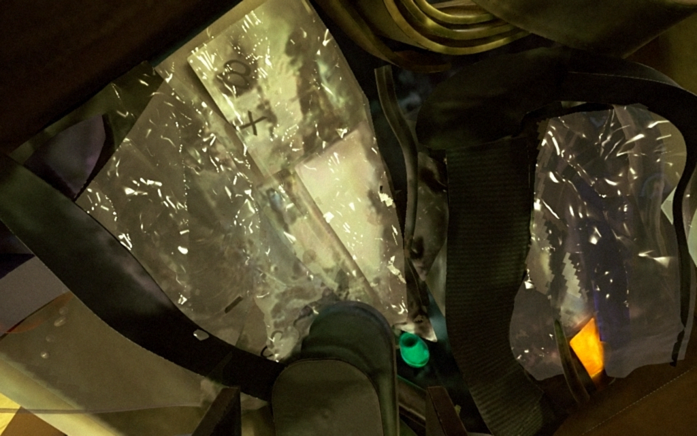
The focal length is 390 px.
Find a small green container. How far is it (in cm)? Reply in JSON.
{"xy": [410, 345], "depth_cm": 22.0}
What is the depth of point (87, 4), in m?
0.10
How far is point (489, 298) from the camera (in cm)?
15.8
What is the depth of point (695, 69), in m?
0.17
